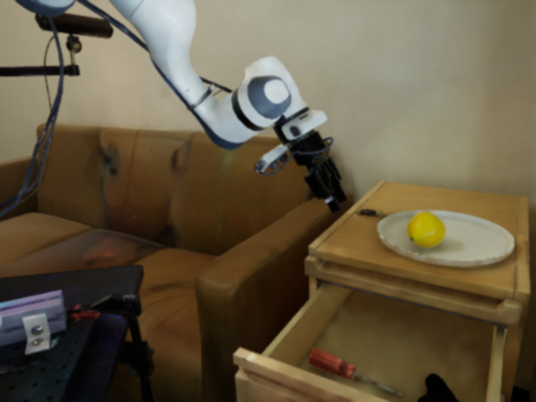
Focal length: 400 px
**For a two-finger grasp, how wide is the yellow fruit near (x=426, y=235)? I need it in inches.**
2.8 in

